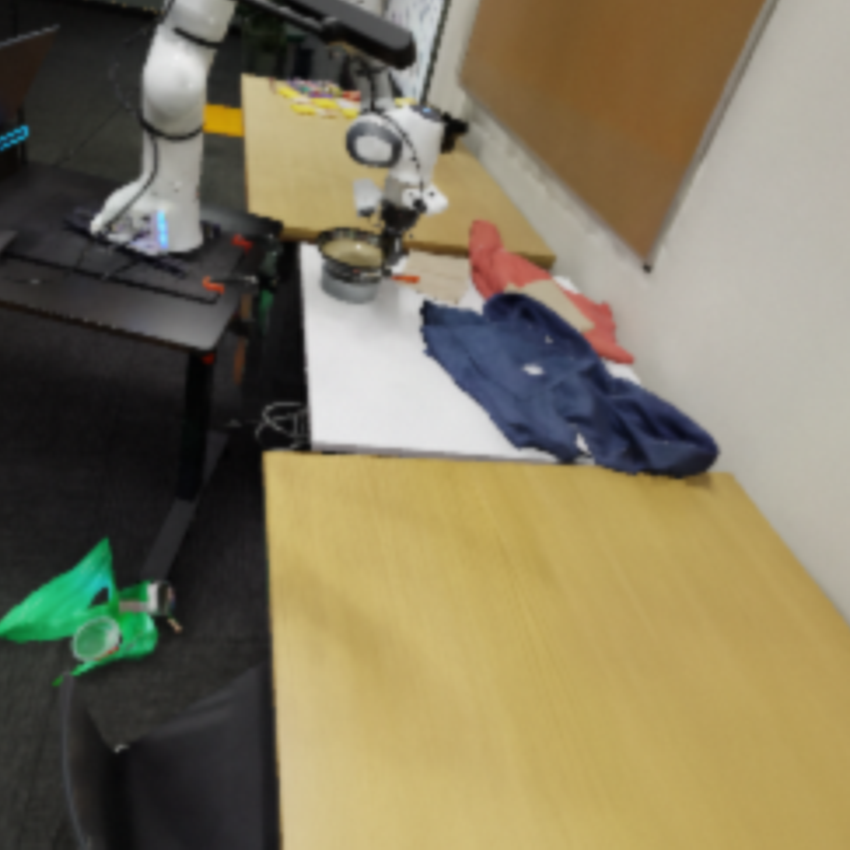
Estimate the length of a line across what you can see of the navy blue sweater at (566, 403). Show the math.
True size ≈ 57.7 cm
Edge pixels: (439, 304), (657, 475)
Apparent size = √((657 − 439)² + (475 − 304)²) = 277 px
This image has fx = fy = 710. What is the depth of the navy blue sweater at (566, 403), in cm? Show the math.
Distance from the camera = focal length × true size ÷ apparent size = 710 × 57.7 ÷ 277 = 147.9 cm
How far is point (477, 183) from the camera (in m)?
2.424
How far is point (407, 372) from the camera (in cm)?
146.5
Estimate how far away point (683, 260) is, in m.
1.587
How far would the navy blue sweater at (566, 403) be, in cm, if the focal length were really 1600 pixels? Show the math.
Distance from the camera = focal length × true size ÷ apparent size = 1600 × 57.7 ÷ 277 = 333.3 cm
